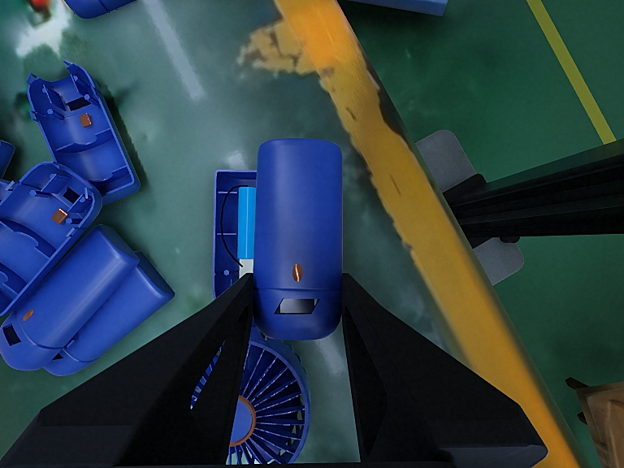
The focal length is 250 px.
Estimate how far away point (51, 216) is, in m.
0.16
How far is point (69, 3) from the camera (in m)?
0.17
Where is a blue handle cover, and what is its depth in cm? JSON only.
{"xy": [68, 136], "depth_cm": 17.7}
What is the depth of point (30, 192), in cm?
14.9
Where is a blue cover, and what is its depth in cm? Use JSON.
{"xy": [298, 233], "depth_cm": 10.9}
